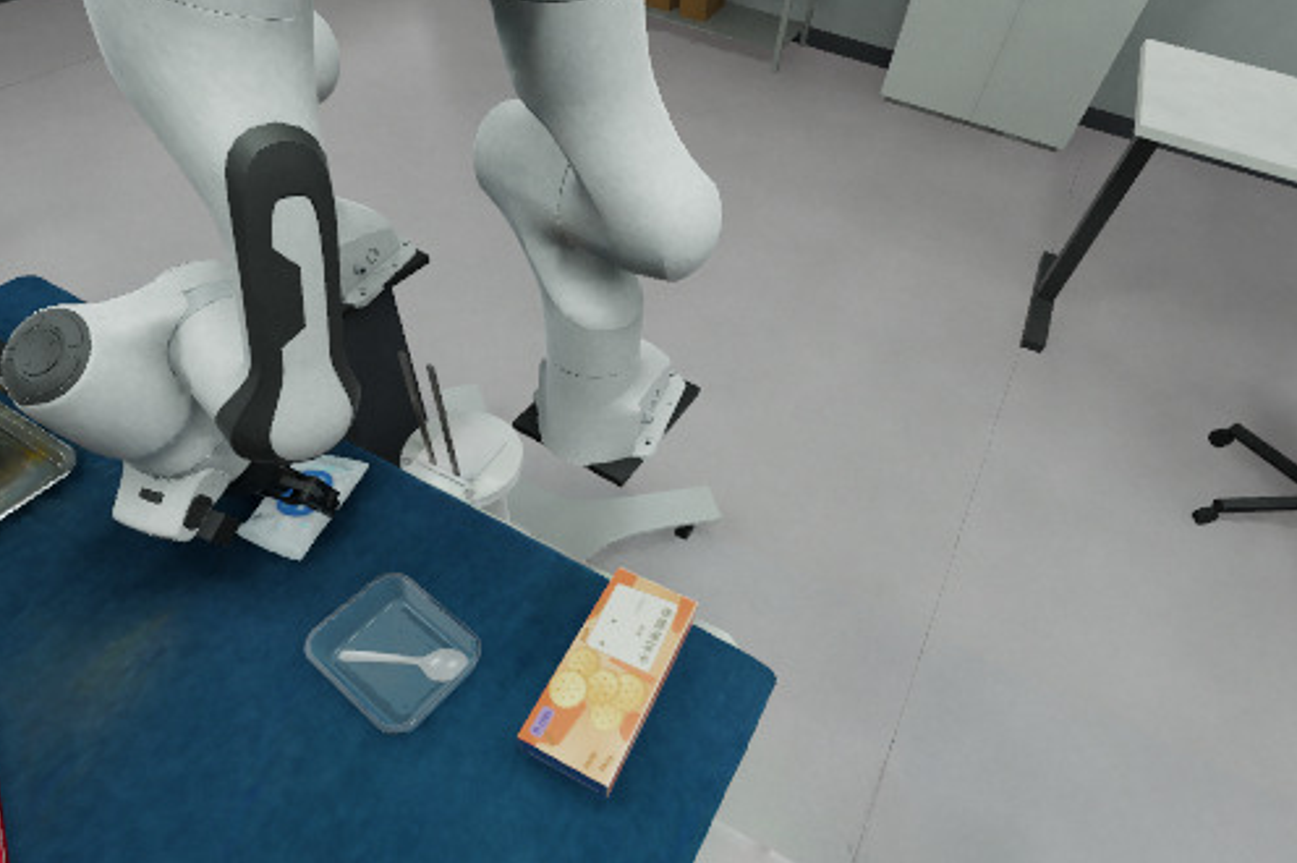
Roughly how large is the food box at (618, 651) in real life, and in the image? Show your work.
Physical size ~ 20.3 cm
Edge pixels: (559, 772), (653, 581)
Apparent size = sqrt((653 - 559)**2 + (772 - 581)**2) = 213 px
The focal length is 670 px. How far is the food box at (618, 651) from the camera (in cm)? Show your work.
Depth = focal length * physical size / apparent size = 670 * 20.3 / 213 = 63.9 cm
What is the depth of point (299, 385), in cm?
47.9
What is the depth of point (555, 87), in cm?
49.3
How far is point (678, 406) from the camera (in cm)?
92.7
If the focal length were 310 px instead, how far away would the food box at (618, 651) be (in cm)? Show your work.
Depth = focal length * physical size / apparent size = 310 * 20.3 / 213 = 29.5 cm
